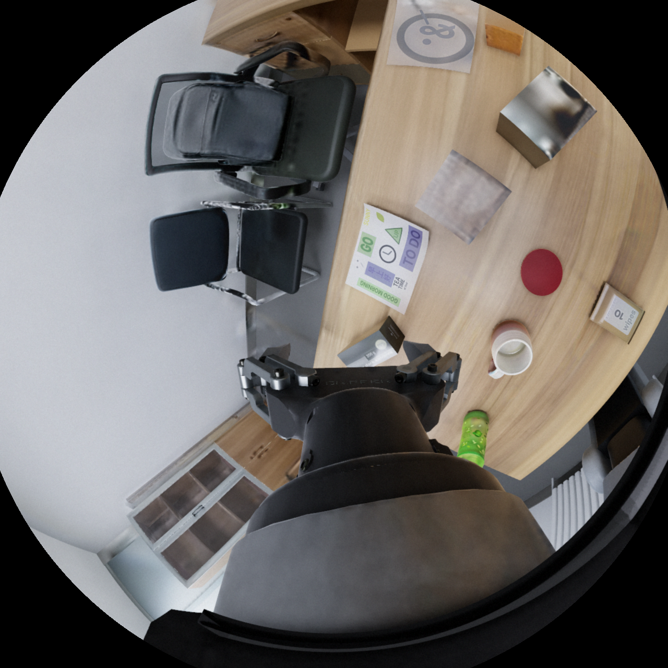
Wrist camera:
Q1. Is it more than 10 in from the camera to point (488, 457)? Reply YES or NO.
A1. YES.

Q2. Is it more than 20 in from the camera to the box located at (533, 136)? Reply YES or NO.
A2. NO.

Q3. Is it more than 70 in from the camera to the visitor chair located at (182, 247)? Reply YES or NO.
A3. NO.

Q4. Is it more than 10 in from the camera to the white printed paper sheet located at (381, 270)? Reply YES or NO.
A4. YES.

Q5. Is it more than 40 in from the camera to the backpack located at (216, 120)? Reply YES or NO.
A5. NO.

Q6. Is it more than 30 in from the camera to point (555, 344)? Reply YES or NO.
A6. NO.

